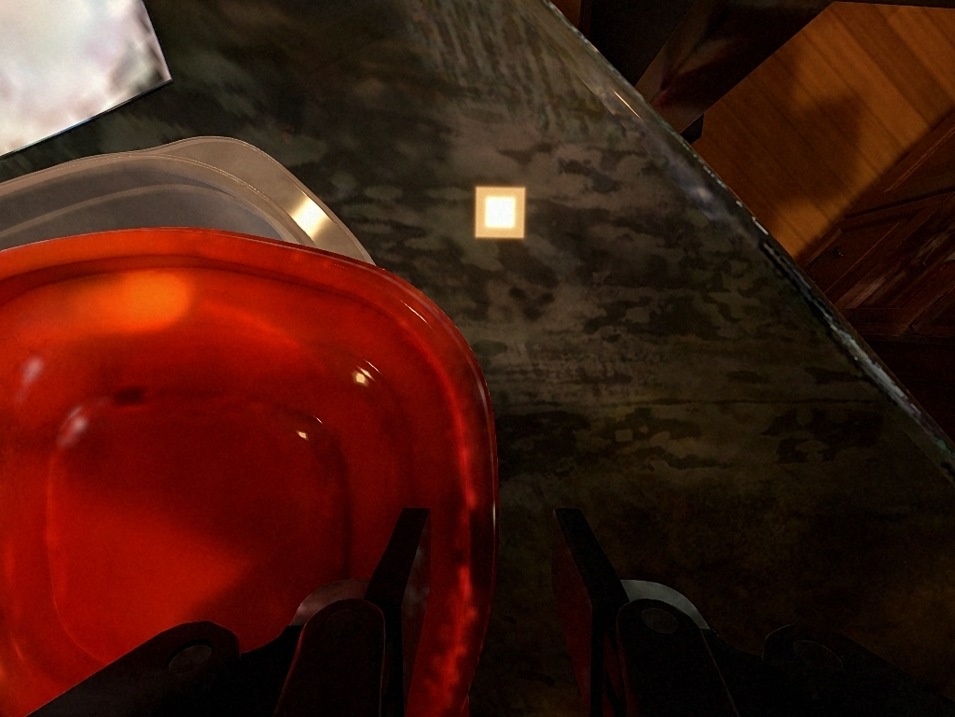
- The gripper should point straight at point (6,357). How far must it move in each in-plane direction, in centimetres? Digits only. Count right and down as positive.
= -12.7, -4.7
- Wrist camera view: which way, up or down, to aim the gripper at point (8,705)?
= down
- I need to know whether point (48,421) is less than 20 centimetres from the hand's fingertips. (yes/no)
= yes
